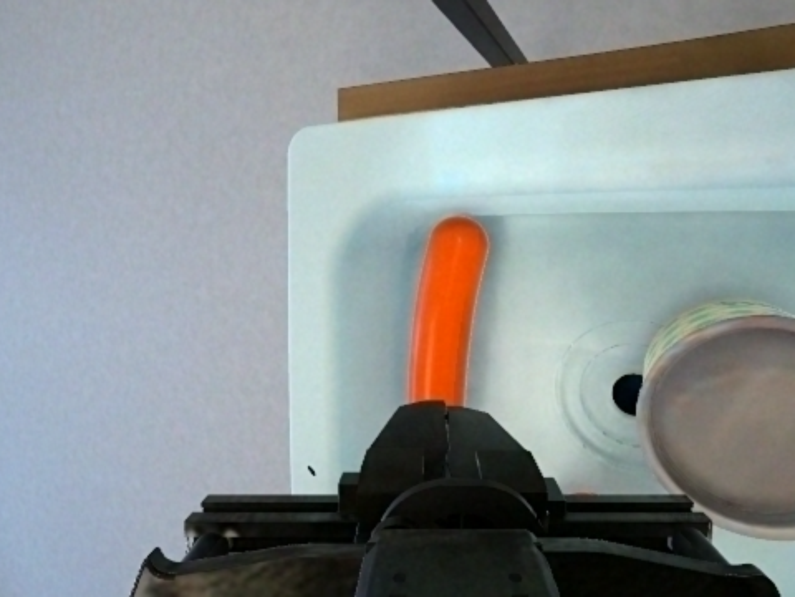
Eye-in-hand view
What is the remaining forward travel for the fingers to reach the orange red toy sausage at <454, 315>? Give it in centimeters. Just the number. 6.7
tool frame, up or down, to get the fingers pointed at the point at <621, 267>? up
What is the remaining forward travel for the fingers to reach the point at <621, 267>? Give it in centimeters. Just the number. 6.7
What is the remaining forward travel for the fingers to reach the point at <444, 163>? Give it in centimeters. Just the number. 3.5
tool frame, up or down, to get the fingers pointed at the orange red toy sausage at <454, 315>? up
